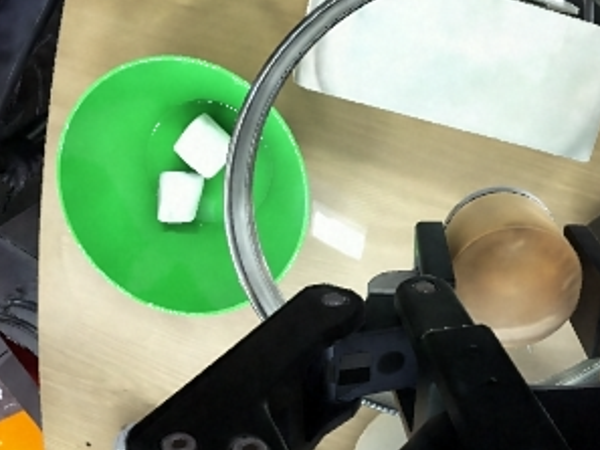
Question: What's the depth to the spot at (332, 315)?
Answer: Roughly 4.4 inches from the viewpoint.

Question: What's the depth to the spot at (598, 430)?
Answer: Roughly 3.2 inches from the viewpoint.

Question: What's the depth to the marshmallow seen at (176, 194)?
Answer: Roughly 15.3 inches from the viewpoint.

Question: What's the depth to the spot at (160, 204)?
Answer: Roughly 15.4 inches from the viewpoint.

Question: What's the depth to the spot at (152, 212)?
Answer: Roughly 16.2 inches from the viewpoint.

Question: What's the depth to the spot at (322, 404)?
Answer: Roughly 4.8 inches from the viewpoint.

